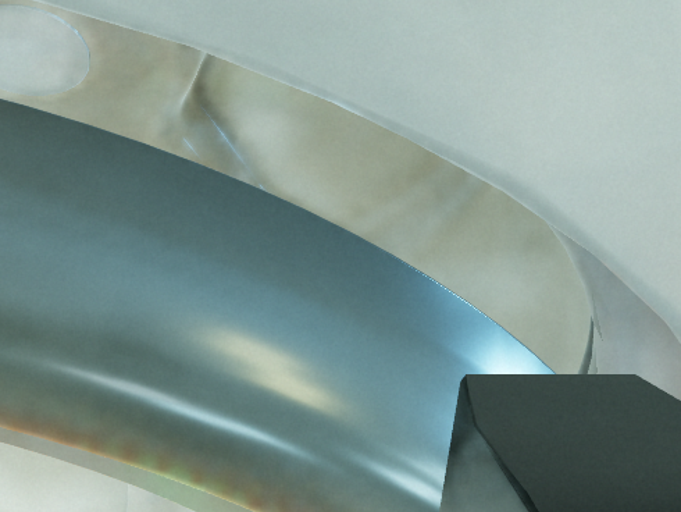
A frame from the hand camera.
Pixel (53, 252) has a depth from the camera of 12.9 centimetres.
Pixel (402, 170) has a depth from the camera of 35.2 centimetres.
Pixel (250, 336) has a depth from the camera of 13.7 centimetres.
Pixel (587, 347) has a depth from the camera of 25.2 centimetres.
Pixel (592, 91) has a depth from the camera of 13.3 centimetres.
Pixel (466, 196) has a depth from the camera of 34.5 centimetres.
Pixel (202, 93) is at a depth of 33.1 centimetres.
The 3D distance between pixel (250, 336) and pixel (53, 252) comes to 2.1 centimetres.
